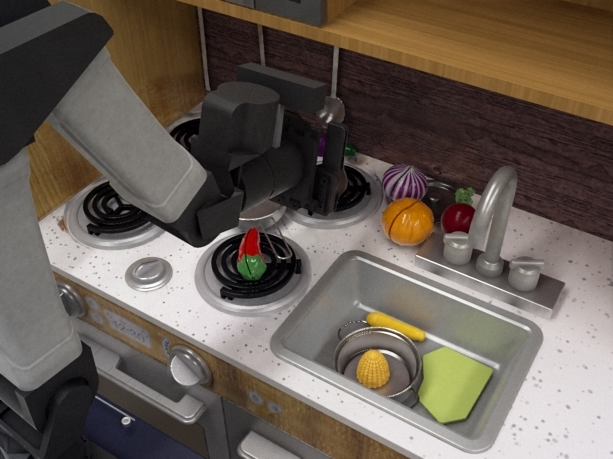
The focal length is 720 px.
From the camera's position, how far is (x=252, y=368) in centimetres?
75.3

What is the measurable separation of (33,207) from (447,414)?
492 mm

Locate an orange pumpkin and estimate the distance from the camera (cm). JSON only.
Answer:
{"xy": [404, 222], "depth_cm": 85.7}

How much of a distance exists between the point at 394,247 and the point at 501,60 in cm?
29.7

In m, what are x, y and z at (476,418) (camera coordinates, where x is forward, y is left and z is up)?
(0.770, -0.183, -0.203)

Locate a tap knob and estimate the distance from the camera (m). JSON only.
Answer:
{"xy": [460, 252], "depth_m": 0.825}

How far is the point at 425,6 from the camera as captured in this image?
74.8cm

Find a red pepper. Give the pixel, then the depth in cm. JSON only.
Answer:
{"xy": [251, 245], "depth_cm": 82.5}

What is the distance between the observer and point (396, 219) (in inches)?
33.91

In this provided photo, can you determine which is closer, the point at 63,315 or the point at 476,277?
the point at 63,315

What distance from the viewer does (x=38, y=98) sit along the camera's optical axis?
41.5 centimetres

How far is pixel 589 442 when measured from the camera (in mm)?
686

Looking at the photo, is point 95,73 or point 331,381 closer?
point 95,73

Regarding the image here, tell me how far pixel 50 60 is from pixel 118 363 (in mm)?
586

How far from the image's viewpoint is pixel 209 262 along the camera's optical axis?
2.827ft

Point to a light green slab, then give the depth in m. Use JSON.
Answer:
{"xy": [449, 378], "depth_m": 0.804}

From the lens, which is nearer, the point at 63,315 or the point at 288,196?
the point at 63,315

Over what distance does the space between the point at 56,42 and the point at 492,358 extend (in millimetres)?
604

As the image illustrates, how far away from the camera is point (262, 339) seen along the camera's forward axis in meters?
0.782

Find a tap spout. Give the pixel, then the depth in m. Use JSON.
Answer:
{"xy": [493, 201], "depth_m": 0.685}

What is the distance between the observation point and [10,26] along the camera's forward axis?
1.335 ft

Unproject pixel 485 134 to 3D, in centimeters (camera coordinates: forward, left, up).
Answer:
(90.3, -22.5, 12.0)
